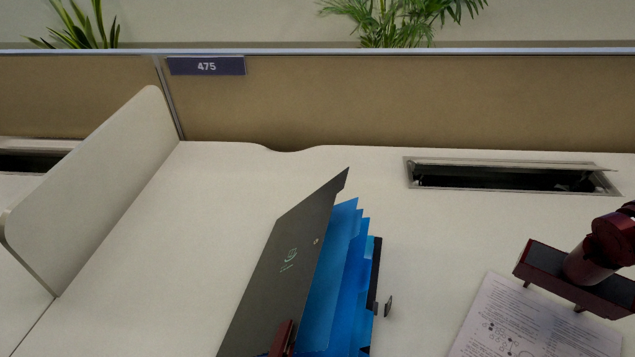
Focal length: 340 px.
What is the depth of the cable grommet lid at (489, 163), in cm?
81.6
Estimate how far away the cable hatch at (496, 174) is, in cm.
83.3
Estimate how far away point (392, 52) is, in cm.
87.1
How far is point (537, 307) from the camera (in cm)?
59.8
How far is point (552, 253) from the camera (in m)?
0.514
